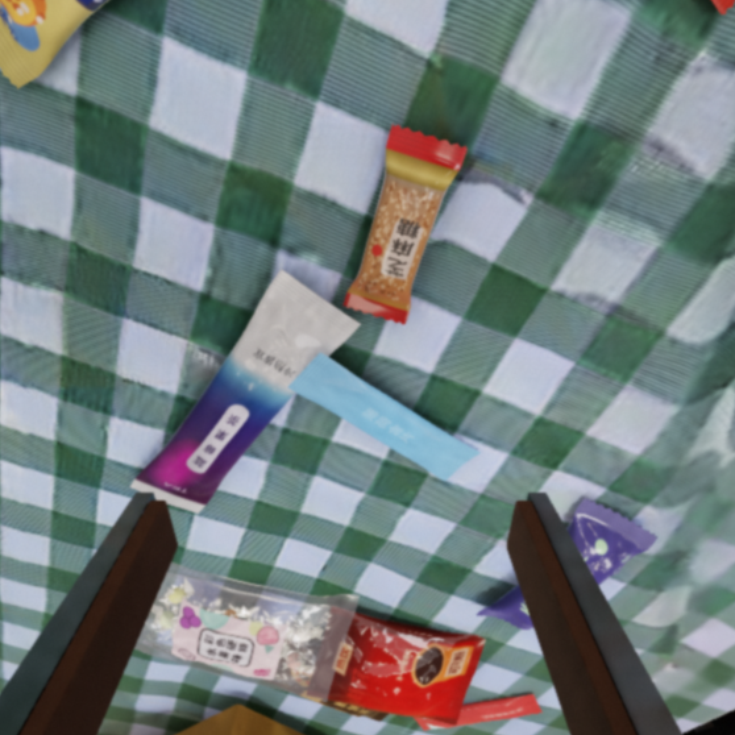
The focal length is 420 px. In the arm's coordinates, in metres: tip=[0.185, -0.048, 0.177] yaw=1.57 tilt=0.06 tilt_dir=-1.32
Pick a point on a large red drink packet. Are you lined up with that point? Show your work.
Large red drink packet: pixel (366, 660)
Spot straight below the gripper: (363, 321)
Offset right in the picture ≈ 0.004 m
Offset up in the picture ≈ -0.239 m
Picture right, in the arm's axes = (cos(yaw), sin(yaw)) = (cos(1.57), sin(1.57)) = (0.001, 1.000)
Picture up, in the arm's axes = (-sin(yaw), cos(yaw)) = (-1.000, 0.001)
Move = offset right × picture right + offset up × picture up = 0.004 × (0.001, 1.000) + (-0.239) × (-1.000, 0.001) = (0.239, 0.004) m
Goal = tip + move = (0.185, -0.048) + (0.239, 0.004) = (0.424, -0.044) m
Length of the move = √(0.239² + 0.004²) = 0.239 m
Lined up (within 0.02 m)? 0.239 ≥ 0.02, so no
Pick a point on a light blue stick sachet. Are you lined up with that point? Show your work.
Light blue stick sachet: pixel (418, 436)
Spot straight below the gripper: (363, 321)
Offset right in the picture ≈ 0.026 m
Offset up in the picture ≈ -0.057 m
Picture right, in the arm's axes = (cos(yaw), sin(yaw)) = (cos(1.57), sin(1.57)) = (0.001, 1.000)
Picture up, in the arm's axes = (-sin(yaw), cos(yaw)) = (-1.000, 0.001)
Move = offset right × picture right + offset up × picture up = 0.026 × (0.001, 1.000) + (-0.057) × (-1.000, 0.001) = (0.057, 0.026) m
Goal = tip + move = (0.185, -0.048) + (0.057, 0.026) = (0.242, -0.022) m
Length of the move = √(0.057² + 0.026²) = 0.063 m
Lined up (within 0.02 m)? 0.063 ≥ 0.02, so no
